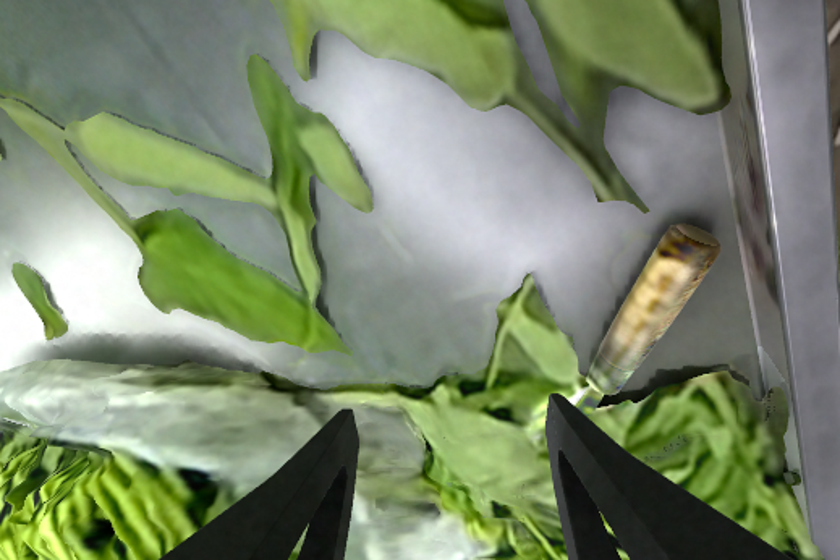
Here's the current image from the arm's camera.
[INFO] the scattered green leaves at column 384, row 5 left/right from fingers (cm): left: 2.4
[INFO] the knife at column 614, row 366 left/right from fingers (cm): right: 9.1
[INFO] the scattered leaf at column 190, row 264 left/right from fingers (cm): left: 16.1
[INFO] the surface at column 47, row 211 left/right from fingers (cm): left: 24.3
[INFO] the surface at column 609, row 293 left/right from fingers (cm): right: 8.9
[INFO] the scattered green leaves at column 384, row 5 ahead of fingertips along the approach axis (cm): 12.6
